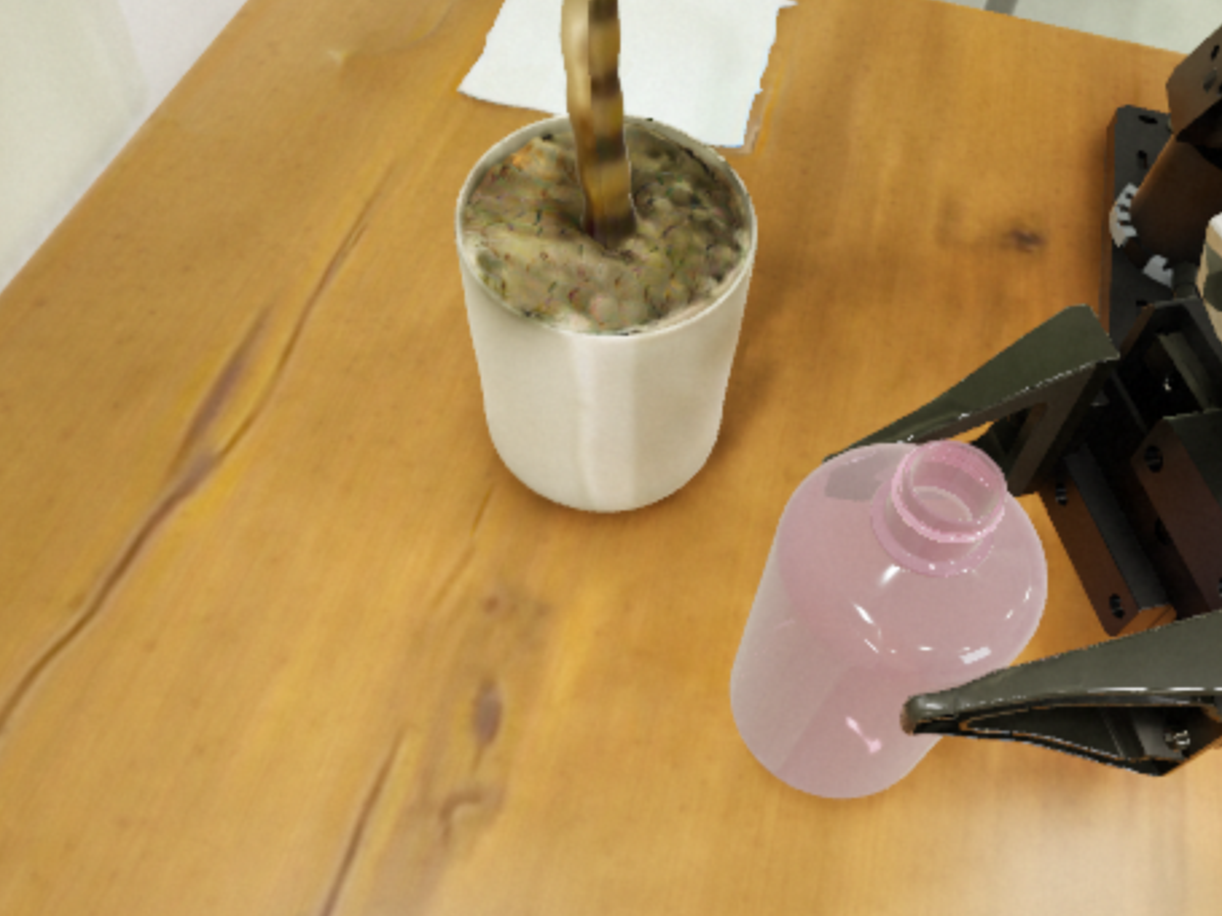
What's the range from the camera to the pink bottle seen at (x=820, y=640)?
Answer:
8.5 in
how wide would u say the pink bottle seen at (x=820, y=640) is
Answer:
2.2 in
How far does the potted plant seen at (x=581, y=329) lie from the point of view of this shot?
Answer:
11.7 in
